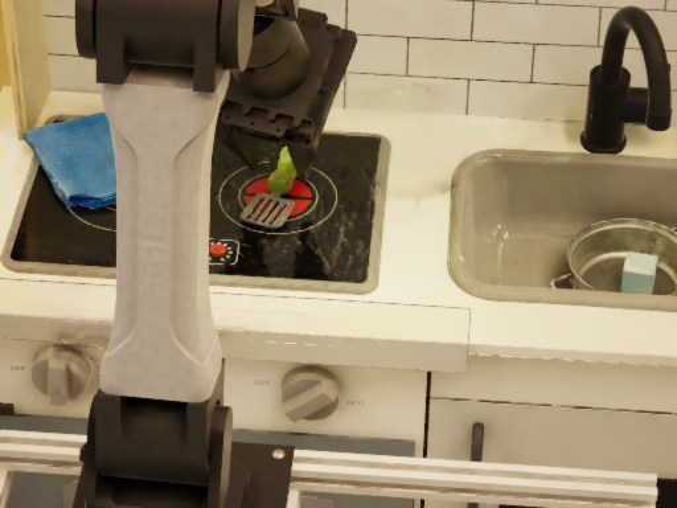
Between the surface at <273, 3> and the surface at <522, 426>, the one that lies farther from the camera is the surface at <522, 426>.
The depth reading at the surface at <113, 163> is 1.71 metres.
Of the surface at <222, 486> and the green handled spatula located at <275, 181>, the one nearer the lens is the surface at <222, 486>.
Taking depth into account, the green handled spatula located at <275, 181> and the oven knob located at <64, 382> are 0.23 metres apart.
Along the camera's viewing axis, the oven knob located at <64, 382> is 1.61 metres out.
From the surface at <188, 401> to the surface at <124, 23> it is 0.23 metres.
